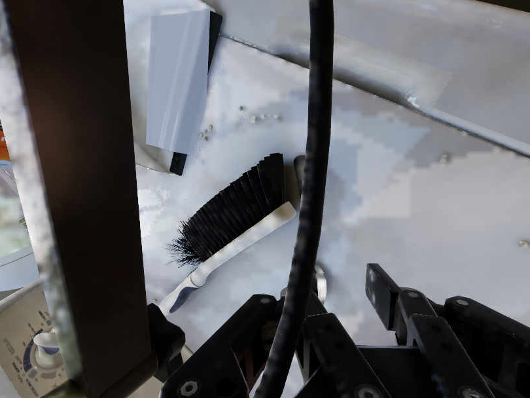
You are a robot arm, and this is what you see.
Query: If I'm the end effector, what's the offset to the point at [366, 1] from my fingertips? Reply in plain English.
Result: 3.4 cm right, 21.2 cm up and 9.3 cm forward in the hand's frame.
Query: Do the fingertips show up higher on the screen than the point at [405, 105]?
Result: No.
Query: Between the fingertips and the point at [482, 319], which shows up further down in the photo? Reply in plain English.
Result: The point at [482, 319] is further down in the photo.
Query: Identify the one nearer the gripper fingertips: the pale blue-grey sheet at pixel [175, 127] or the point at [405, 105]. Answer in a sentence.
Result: The point at [405, 105] sits closer.
